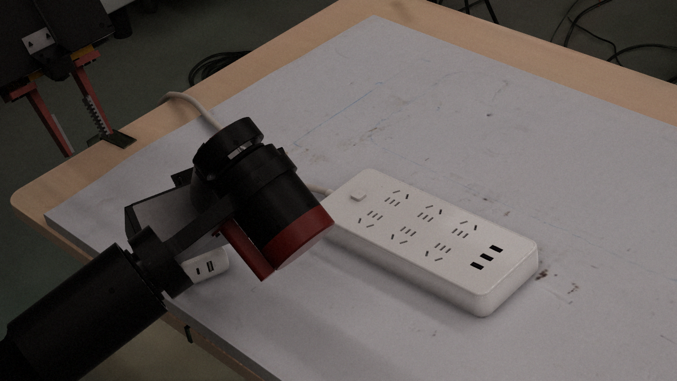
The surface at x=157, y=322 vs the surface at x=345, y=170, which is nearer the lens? surface at x=345, y=170
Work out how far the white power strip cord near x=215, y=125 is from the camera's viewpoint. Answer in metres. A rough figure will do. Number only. 1.3
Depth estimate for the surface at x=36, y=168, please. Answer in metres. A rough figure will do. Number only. 2.4
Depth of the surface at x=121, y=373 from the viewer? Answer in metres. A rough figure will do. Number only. 1.9
